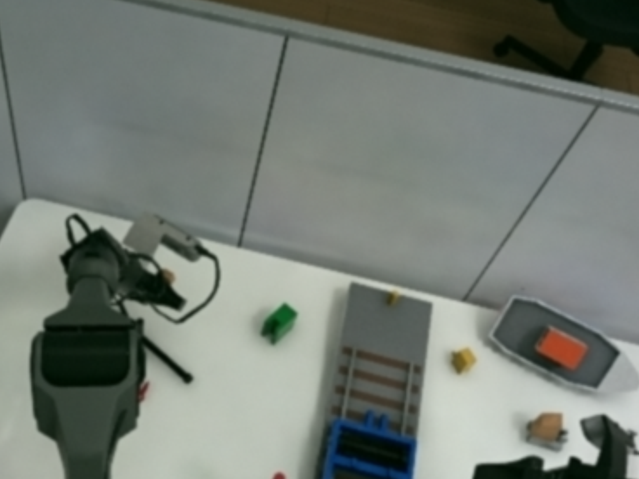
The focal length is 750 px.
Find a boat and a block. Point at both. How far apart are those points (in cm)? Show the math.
Boat: pixel (563, 335), depth ≈ 115.3 cm
Block: pixel (539, 436), depth ≈ 112.5 cm
Gap across the image ≈ 15.8 cm
Depth gap = 115.3 - 112.5 = 2.8 cm
Total distance = √(gap across the image² + depth gap²) = √(15.8² + 2.8²) = 16.0 cm
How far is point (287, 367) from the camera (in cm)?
116.9
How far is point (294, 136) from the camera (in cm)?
108.7
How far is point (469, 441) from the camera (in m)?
1.131
